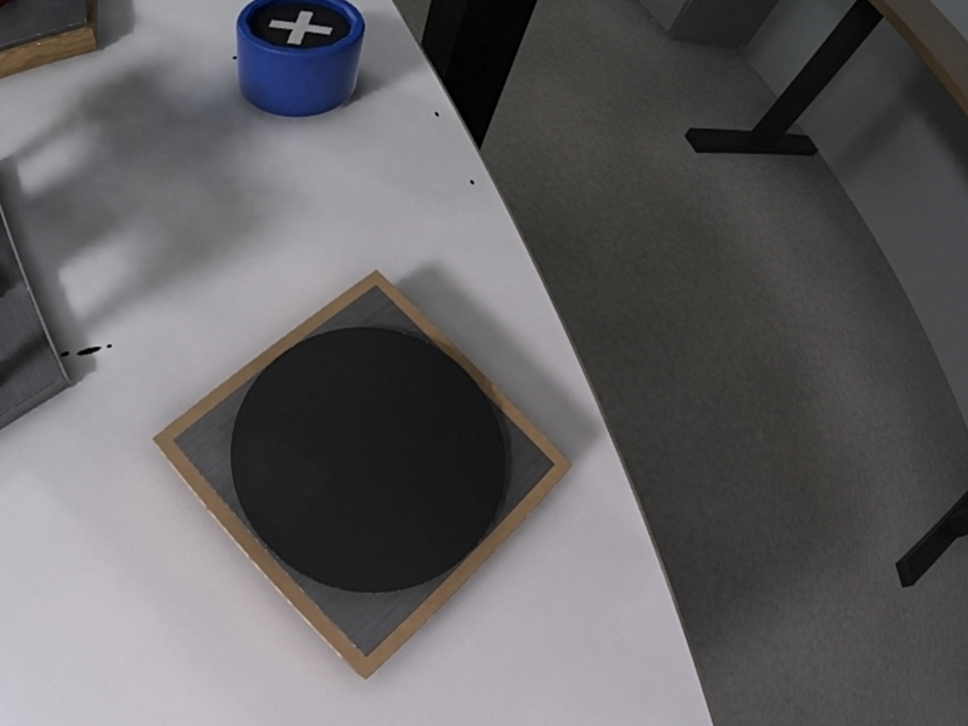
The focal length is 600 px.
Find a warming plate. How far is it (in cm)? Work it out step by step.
Position in the image: (335, 500)
Edge pixels: (257, 356), (471, 575)
Span in pixels = sqrt((471 - 257)**2 + (575 - 356)**2) = 306 px
True span ~ 10.0 cm
Distance from the camera = focal length * true span / span in pixels = 600 * 10.0 / 306 = 19.6 cm
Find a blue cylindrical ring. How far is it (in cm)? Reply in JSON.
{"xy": [316, 39], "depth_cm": 24.6}
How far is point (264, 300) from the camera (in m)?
0.229
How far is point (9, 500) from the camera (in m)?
0.181
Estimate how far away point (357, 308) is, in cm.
20.9
